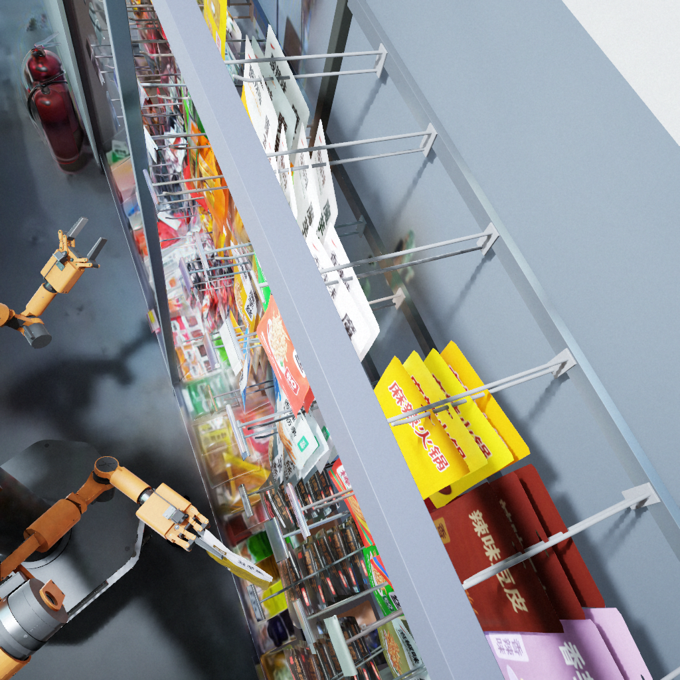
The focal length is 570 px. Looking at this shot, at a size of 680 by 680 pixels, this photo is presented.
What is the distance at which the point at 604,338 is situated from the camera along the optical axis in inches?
27.31

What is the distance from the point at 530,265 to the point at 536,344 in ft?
0.38

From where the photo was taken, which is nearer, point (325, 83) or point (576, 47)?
point (576, 47)

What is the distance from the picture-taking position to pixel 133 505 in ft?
5.61

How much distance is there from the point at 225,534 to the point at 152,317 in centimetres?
89.9

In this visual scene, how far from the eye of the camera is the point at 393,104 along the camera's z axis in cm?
98.9

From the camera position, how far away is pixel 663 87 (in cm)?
55.5

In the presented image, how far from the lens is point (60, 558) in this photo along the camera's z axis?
1.61m

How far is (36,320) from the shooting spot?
4.971ft

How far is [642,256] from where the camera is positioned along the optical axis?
614mm

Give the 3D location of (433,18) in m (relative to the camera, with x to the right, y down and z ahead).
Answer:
(0.137, -0.468, 0.827)

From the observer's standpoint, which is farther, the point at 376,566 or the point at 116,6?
the point at 376,566

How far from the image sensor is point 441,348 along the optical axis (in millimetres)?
1065

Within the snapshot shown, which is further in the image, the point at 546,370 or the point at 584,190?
the point at 546,370

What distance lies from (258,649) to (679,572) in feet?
4.94

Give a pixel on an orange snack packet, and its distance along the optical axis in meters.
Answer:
(217,210), 1.360 meters

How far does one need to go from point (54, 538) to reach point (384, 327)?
80.2cm

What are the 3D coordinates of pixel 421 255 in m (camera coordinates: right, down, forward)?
(0.149, -0.154, 1.041)
